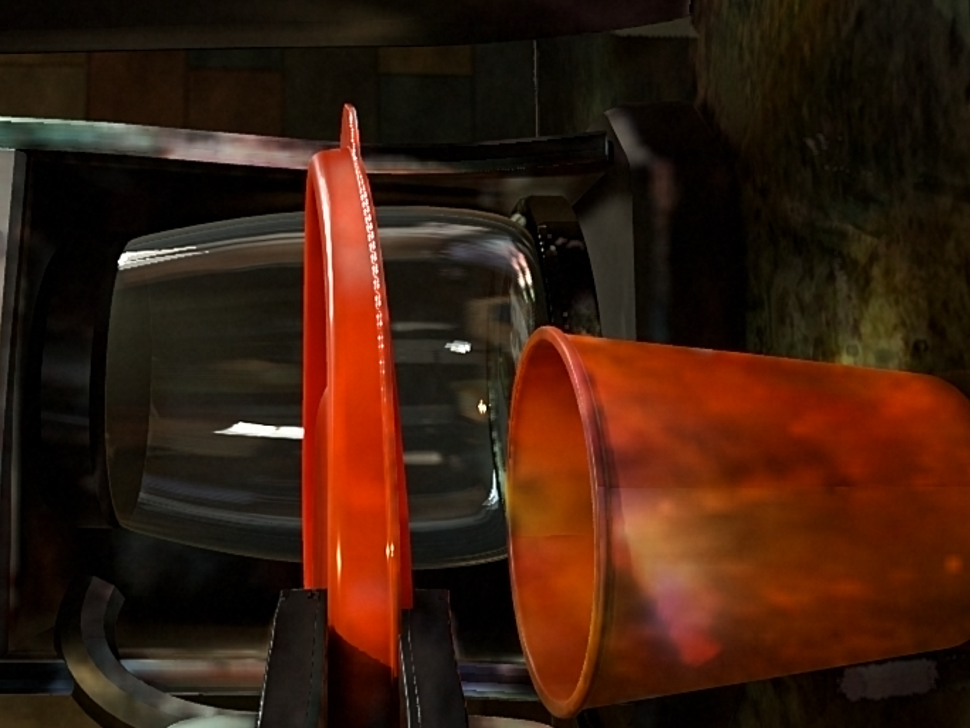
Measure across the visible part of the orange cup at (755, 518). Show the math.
Real span ≈ 6.3 cm
Edge pixels: (724, 350), (784, 675)
Apparent span = √((784 - 724)² + (675 - 350)²) = 330 px
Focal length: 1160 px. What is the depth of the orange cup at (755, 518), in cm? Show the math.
Depth = focal length · real span / apparent span = 1160 · 6.3 / 330 = 22.1 cm
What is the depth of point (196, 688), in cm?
34.3
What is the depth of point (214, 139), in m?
0.371
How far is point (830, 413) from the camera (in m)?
0.219
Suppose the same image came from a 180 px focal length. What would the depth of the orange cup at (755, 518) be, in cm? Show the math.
Depth = focal length · real span / apparent span = 180 · 6.3 / 330 = 3.4 cm
